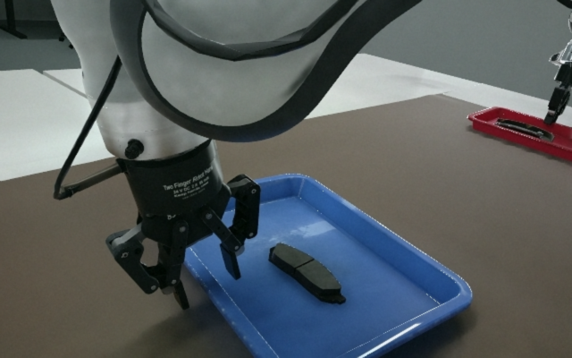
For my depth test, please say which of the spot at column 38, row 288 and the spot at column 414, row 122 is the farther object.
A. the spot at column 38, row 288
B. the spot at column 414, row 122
B
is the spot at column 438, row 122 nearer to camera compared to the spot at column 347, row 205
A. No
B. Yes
A
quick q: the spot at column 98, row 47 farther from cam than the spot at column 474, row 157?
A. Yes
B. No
B
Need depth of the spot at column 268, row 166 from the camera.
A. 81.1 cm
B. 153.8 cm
A
